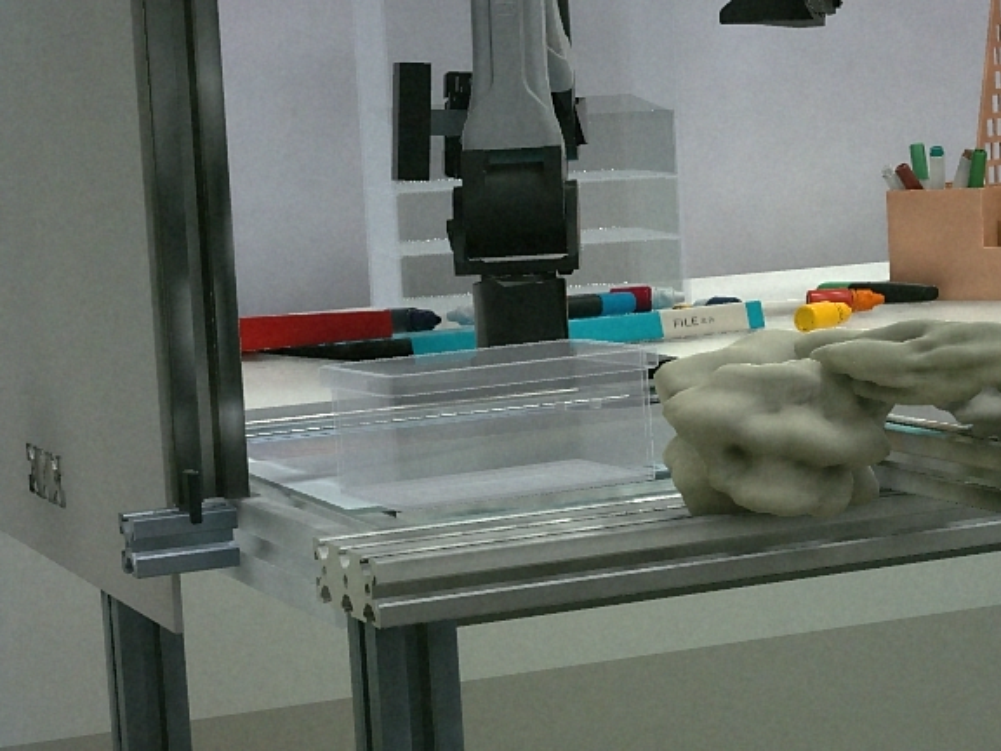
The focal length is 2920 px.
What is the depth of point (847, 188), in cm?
283.9
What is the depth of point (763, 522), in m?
1.347
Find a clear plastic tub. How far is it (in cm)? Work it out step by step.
Position in the image: (583, 431)
Endpoints: (335, 441), (649, 408)
Apparent size = √((649 − 335)² + (441 − 408)²) = 316 px
Real size ≈ 15.2 cm
Distance = focal length × real size / apparent size = 2920 × 15.2 / 316 = 140.5 cm
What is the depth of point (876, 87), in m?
2.844
